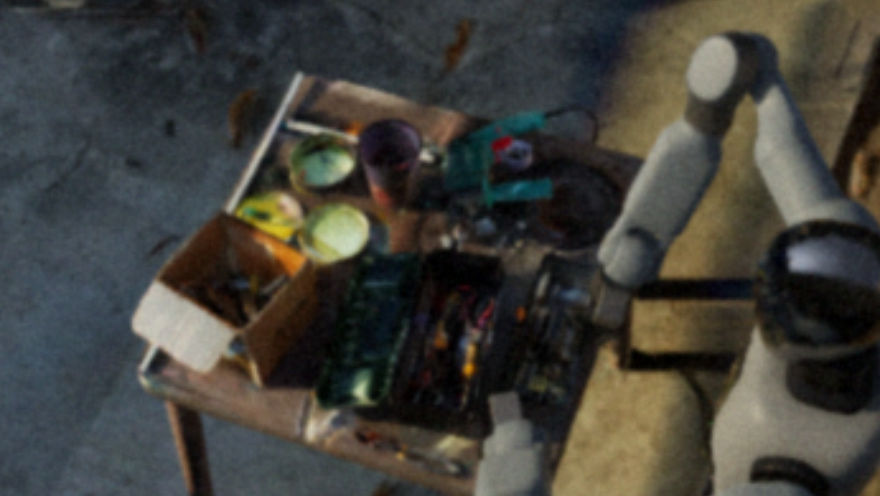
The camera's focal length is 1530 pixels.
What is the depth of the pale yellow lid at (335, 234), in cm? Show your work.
True size ≈ 13.4 cm
Opposite edges: (298, 234), (368, 234)
Apparent size = 368 - 298 = 70 px
Depth = focal length · true size / apparent size = 1530 · 13.4 / 70 = 292.9 cm
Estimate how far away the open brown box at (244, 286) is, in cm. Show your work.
True size ≈ 28.2 cm
Opposite edges: (190, 366), (279, 236)
Apparent size = √((279 - 190)² + (366 - 236)²) = 158 px
Depth = focal length · true size / apparent size = 1530 · 28.2 / 158 = 273.1 cm
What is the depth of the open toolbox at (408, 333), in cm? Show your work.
True size ≈ 28.1 cm
Opposite edges: (338, 320), (487, 349)
Apparent size = √((487 - 338)² + (349 - 320)²) = 152 px
Depth = focal length · true size / apparent size = 1530 · 28.1 / 152 = 282.8 cm
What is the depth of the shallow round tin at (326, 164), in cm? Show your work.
True size ≈ 13.8 cm
Opposite edges: (288, 164), (358, 164)
Apparent size = 358 - 288 = 70 px
Depth = focal length · true size / apparent size = 1530 · 13.8 / 70 = 301.6 cm
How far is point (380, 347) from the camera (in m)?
2.642
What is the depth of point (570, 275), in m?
2.782
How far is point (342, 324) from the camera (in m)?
2.731
